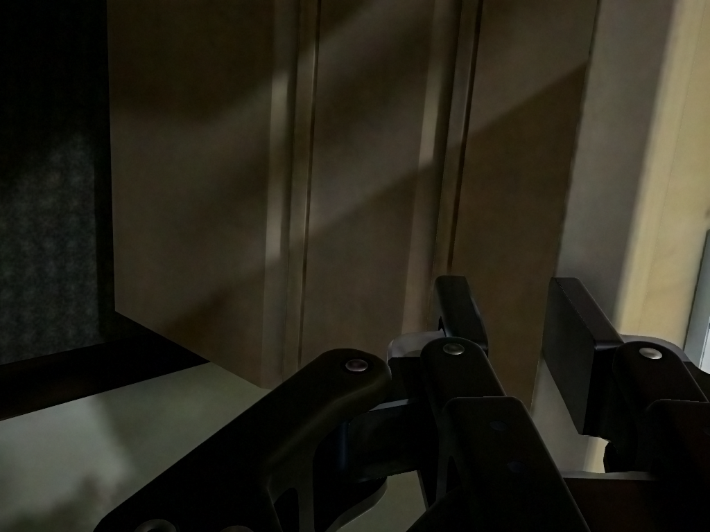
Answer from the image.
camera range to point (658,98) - 150 millimetres.
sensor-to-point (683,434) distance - 93 millimetres.
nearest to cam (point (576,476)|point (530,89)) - Point (576,476).
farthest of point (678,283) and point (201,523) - Point (678,283).
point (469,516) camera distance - 87 millimetres.
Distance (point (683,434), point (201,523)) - 65 millimetres.
